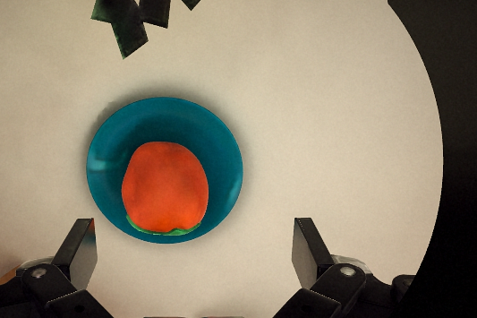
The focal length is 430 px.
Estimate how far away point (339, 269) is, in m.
0.138
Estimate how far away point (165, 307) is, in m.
0.316
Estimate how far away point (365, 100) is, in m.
0.268
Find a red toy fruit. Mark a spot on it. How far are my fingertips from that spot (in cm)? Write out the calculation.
Where the fingertips would meet: pixel (195, 225), depth ≈ 19.5 cm
Red toy fruit: pixel (165, 187), depth ≈ 23.1 cm
Forward = object depth − fingertip depth = 23.1 − 19.5 = 3.6 cm
Right of the fingertips ≈ -1.7 cm
Down from the fingertips ≈ -1.5 cm
Total distance = √(forward² + right² + down²) = √(3.6² + (-1.7)² + (-1.5)²) = 4.3 cm
